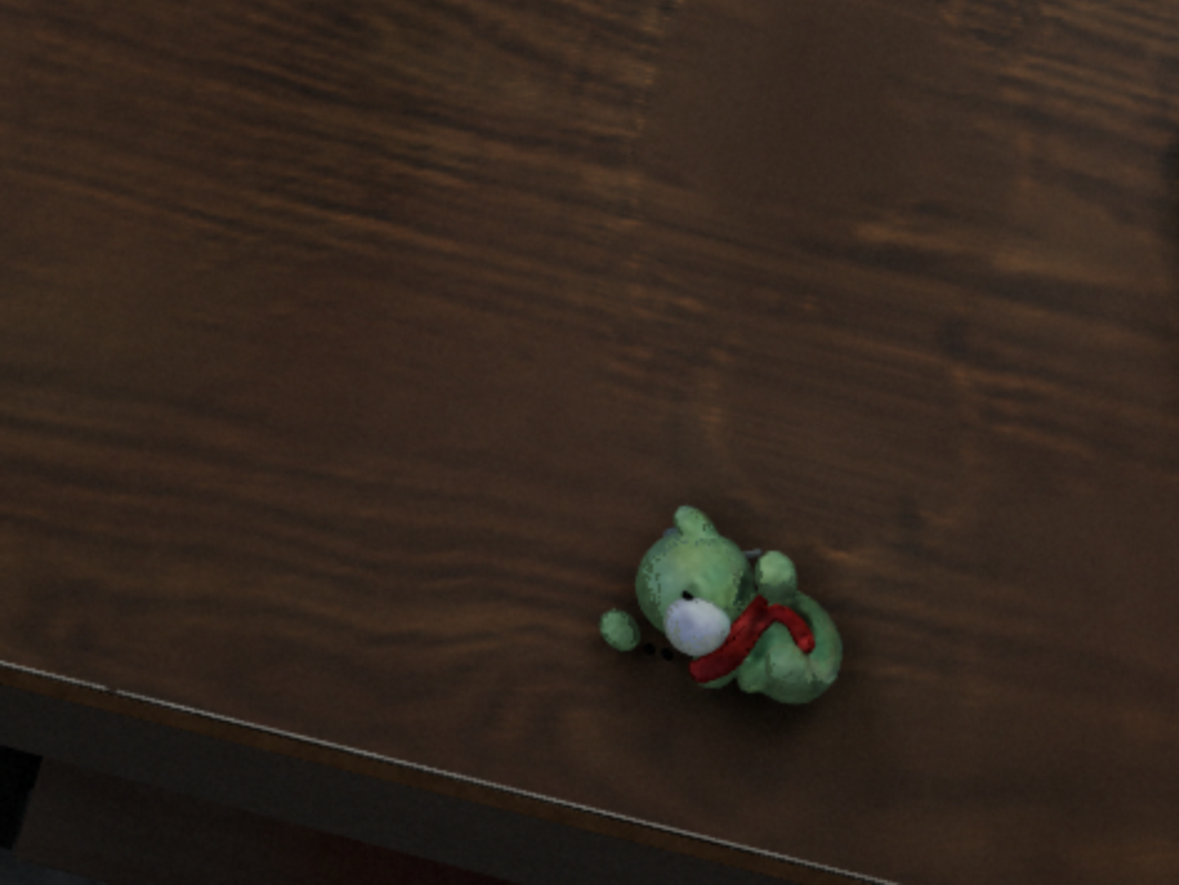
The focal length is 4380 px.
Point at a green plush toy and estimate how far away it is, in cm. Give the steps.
Pixel: (679, 594)
Opposite edges: (673, 528), (804, 702)
Span in pixels = sqrt((804 - 673)**2 + (702 - 528)**2) = 218 px
Actual span ~ 6.1 cm
Depth = focal length * actual span / span in pixels = 4380 * 6.1 / 218 = 122.6 cm
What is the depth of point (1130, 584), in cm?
125.1
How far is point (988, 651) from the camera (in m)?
1.247
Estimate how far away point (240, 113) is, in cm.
127.5
